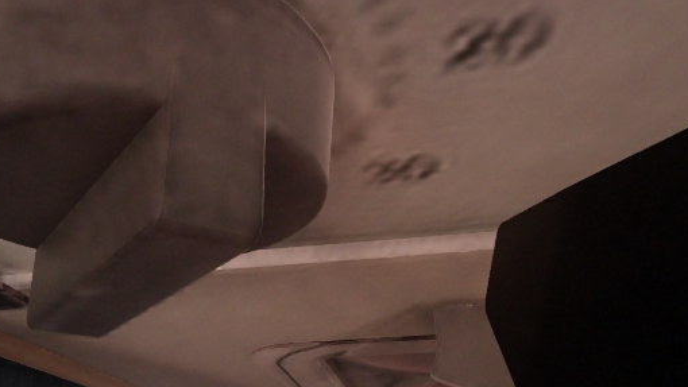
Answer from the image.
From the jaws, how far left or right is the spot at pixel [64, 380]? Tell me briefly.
12.4 centimetres to the left.
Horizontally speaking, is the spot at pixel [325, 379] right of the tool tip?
Yes
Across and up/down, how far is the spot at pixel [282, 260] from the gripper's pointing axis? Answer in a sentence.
To line the gripper up with the spot at pixel [282, 260] in its own frame, it should move 0.7 centimetres to the right and 2.5 centimetres down.
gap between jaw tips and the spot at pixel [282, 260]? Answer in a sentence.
The gap is 4.4 centimetres.
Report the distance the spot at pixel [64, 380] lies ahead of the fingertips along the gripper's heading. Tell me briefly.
23.7 centimetres along the approach axis.
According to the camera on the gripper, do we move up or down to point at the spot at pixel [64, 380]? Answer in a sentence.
Shift down, then it points at the spot at pixel [64, 380].
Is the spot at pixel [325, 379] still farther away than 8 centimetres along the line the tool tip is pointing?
Yes
